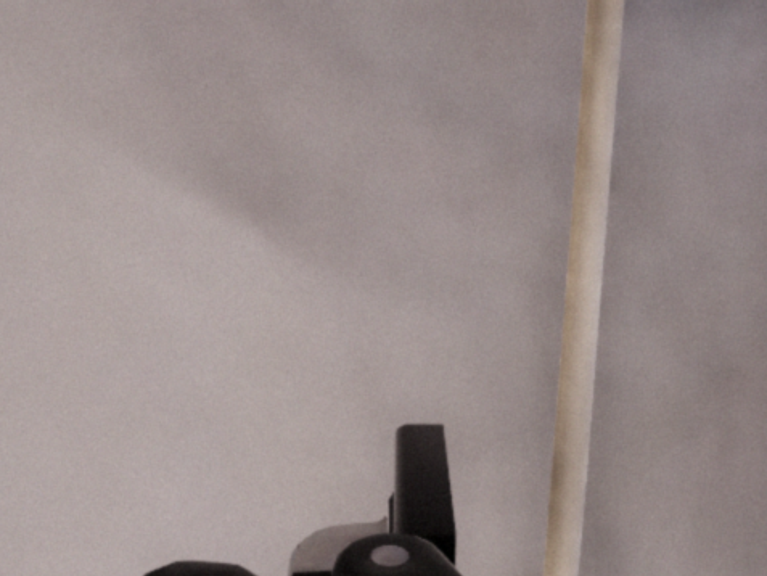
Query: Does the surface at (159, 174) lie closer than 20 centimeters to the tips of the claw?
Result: yes
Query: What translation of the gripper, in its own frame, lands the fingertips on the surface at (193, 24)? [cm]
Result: left 7.5, up 6.1, forward 6.9
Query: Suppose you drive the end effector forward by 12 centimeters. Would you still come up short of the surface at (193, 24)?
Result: no
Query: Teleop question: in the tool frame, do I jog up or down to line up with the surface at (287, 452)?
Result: down
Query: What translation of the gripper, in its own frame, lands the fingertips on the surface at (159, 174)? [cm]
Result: left 8.1, up 3.4, forward 5.6
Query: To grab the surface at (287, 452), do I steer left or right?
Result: left
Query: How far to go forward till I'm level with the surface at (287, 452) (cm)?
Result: 3.4
